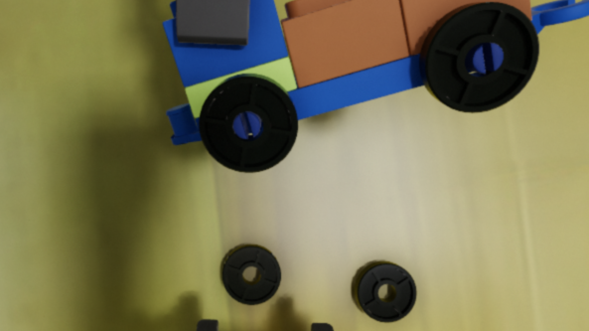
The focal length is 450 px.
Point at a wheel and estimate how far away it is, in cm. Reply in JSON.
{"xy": [242, 285], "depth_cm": 20.6}
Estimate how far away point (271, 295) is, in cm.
20.4
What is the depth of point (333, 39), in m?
0.118
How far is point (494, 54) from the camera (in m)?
0.109
